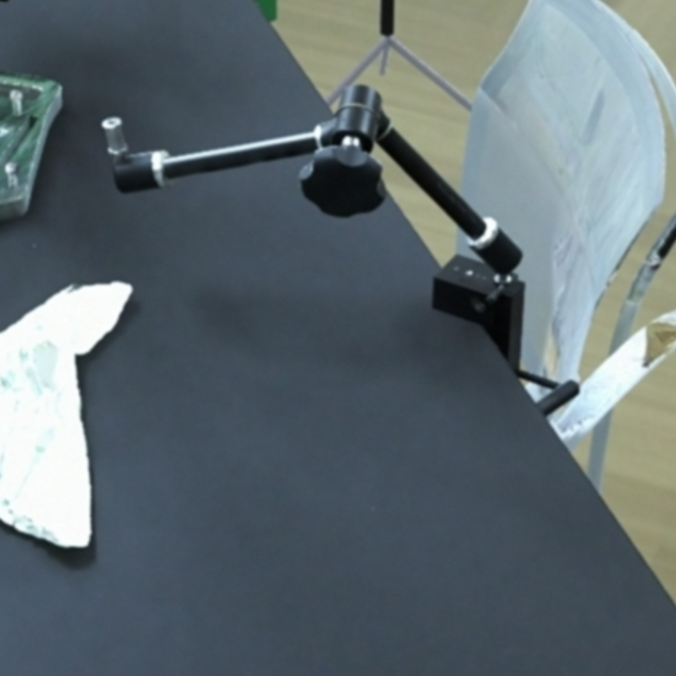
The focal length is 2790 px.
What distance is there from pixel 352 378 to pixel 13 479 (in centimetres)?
32.5

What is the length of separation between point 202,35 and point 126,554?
0.840 metres

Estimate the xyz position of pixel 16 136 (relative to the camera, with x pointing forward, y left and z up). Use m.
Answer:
(2.719, 0.312, 0.196)

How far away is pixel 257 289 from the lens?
100.09 inches

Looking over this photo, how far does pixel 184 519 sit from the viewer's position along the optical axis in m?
2.274

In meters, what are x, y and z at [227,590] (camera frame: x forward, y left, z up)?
(2.203, 0.087, -0.199)

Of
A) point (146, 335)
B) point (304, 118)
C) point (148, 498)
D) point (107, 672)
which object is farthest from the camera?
point (304, 118)

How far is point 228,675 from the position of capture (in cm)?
212.3

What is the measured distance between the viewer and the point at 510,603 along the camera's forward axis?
2194 mm

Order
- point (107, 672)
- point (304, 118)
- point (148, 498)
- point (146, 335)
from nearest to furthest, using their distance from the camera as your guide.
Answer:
1. point (107, 672)
2. point (148, 498)
3. point (146, 335)
4. point (304, 118)

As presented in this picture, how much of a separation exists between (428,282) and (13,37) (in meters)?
0.610

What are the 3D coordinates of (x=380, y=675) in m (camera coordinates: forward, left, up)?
(2.125, -0.032, -0.257)

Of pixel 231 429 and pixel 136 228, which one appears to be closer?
pixel 231 429

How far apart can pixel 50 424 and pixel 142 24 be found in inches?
28.84

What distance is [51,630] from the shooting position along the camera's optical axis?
216.3 cm

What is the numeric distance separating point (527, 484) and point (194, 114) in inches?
25.92

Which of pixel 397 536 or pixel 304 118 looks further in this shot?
pixel 304 118

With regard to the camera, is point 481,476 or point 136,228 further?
point 136,228

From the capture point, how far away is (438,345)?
2.476 m

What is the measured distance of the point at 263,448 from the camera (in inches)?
92.56

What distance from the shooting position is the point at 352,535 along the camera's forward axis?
88.99 inches

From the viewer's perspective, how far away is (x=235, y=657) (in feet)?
7.019

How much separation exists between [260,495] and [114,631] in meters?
0.200
